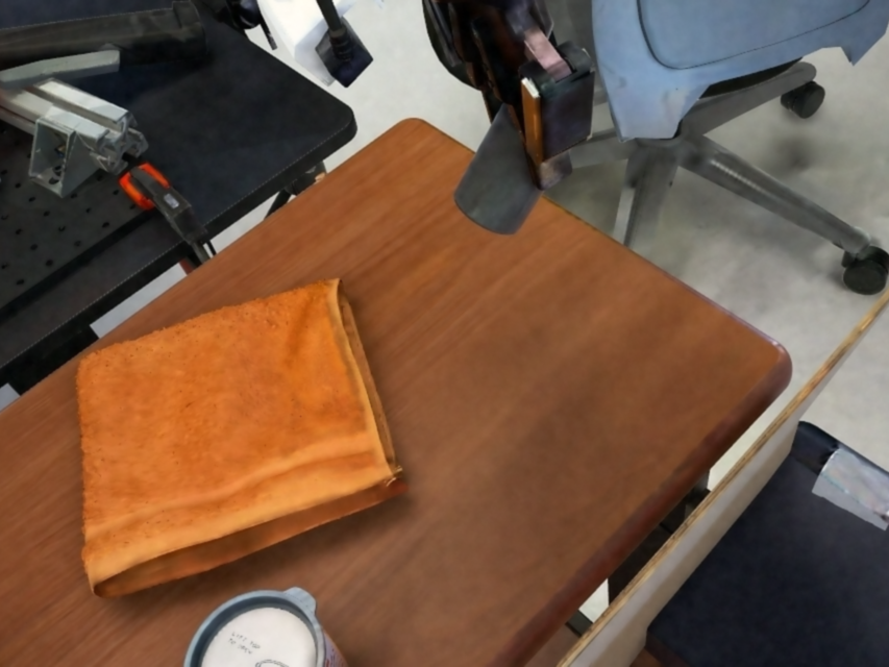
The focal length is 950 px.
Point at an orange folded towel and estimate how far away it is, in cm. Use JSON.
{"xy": [172, 434], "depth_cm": 54.9}
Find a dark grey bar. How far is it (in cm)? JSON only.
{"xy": [99, 41], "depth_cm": 81.7}
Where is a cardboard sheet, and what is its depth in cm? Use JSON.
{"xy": [610, 645], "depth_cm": 50.2}
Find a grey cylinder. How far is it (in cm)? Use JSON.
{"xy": [499, 171], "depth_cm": 50.3}
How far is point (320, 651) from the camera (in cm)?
42.5
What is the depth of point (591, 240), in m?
0.627
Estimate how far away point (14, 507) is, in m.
0.557
